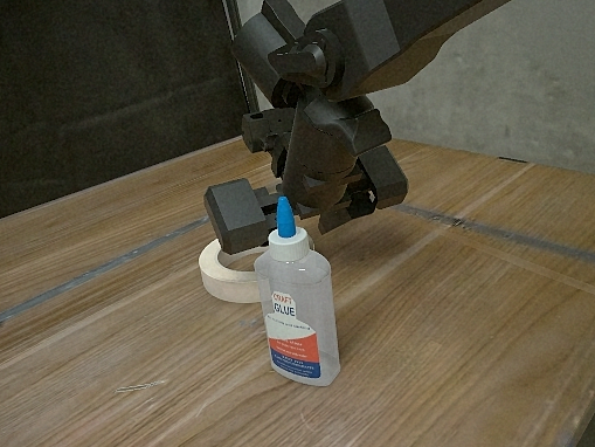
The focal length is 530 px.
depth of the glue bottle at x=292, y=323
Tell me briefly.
Maybe 37.4 centimetres.
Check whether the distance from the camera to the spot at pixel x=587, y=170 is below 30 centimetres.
Nope.
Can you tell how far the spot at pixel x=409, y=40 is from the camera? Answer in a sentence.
The camera is 29.2 centimetres from the spot at pixel x=409, y=40.
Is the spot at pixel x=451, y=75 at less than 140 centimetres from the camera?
Yep.
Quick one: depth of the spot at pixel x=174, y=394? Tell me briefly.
Around 40.8 centimetres.
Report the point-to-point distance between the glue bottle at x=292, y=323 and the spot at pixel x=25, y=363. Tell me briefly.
Around 24.7 centimetres.
